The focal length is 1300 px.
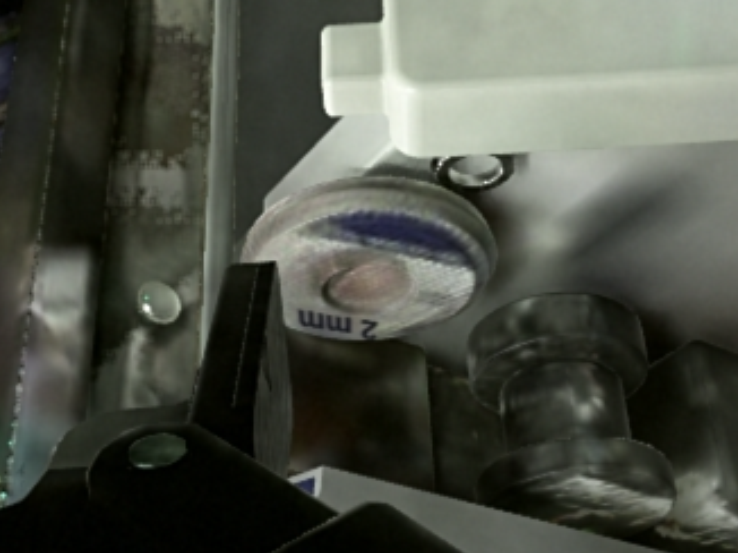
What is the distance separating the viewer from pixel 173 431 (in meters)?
0.111

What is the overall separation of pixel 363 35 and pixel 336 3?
203 mm

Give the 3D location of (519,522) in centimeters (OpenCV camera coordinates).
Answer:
(2.7, 4.4, 23.4)

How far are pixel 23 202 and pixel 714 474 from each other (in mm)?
146

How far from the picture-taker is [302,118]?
34.8 centimetres

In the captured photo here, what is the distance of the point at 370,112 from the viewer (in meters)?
0.184

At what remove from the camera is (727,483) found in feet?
0.863

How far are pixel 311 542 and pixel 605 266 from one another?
178mm

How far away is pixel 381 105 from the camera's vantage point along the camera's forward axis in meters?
0.183

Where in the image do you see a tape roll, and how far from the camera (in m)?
(426, 252), 0.230 m

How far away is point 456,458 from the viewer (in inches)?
10.92

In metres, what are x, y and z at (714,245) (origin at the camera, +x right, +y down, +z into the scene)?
(0.068, -0.006, 0.254)

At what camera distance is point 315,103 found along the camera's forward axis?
35.5 cm

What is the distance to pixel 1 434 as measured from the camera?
0.207m

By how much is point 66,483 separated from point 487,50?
87 mm
